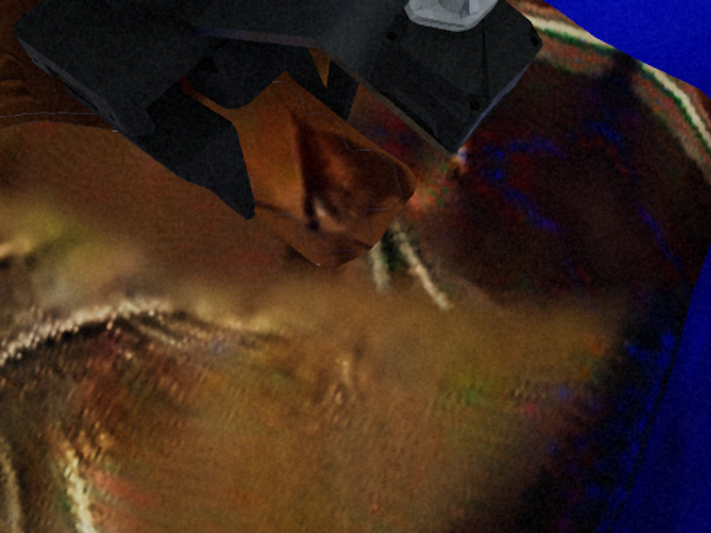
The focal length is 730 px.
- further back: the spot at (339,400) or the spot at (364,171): spot at (339,400)
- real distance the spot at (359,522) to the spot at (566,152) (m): 0.204
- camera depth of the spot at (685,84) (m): 0.371
